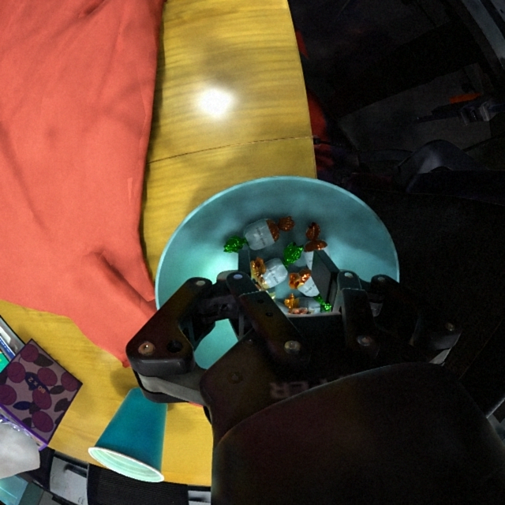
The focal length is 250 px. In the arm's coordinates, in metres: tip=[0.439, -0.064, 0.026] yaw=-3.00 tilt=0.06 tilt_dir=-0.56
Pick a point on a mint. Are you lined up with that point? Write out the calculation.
Mint: at (263, 233)
Where the gripper would land: (275, 243)
Offset right in the picture ≈ -0.011 m
Offset up in the picture ≈ 0.012 m
Picture right, in the arm's axes = (cos(yaw), sin(yaw)) = (cos(-3.00), sin(-3.00)) = (-0.990, -0.141)
Picture up, in the arm's axes = (-sin(yaw), cos(yaw)) = (0.141, -0.990)
Move = offset right * picture right + offset up * picture up = -0.011 * (-0.990, -0.141) + 0.012 * (0.141, -0.990) = (0.013, -0.010) m
Goal = tip + move = (0.439, -0.064) + (0.013, -0.010) = (0.452, -0.074) m
Length of the move = sqrt(0.013^2 + (-0.010)^2) = 0.016 m
Lined up (within 0.02 m)? 0.016 < 0.02, so yes
